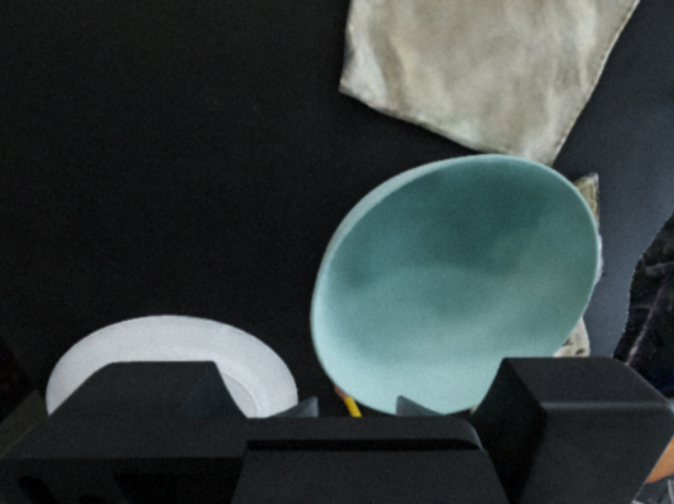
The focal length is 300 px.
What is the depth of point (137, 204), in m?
0.186
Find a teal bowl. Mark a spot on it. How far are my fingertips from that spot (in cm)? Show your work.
Where the fingertips would meet: pixel (356, 403), depth ≈ 14.9 cm
Teal bowl: pixel (409, 305), depth ≈ 24.6 cm
Ahead = object depth - fingertip depth = 24.6 - 14.9 = 9.7 cm
Right of the fingertips ≈ 4.6 cm
Down from the fingertips ≈ -3.2 cm
Distance = √(ahead² + right² + down²) = √(9.7² + 4.6² + (-3.2)²) = 11.2 cm
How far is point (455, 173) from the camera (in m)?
0.187
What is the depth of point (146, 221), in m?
0.191
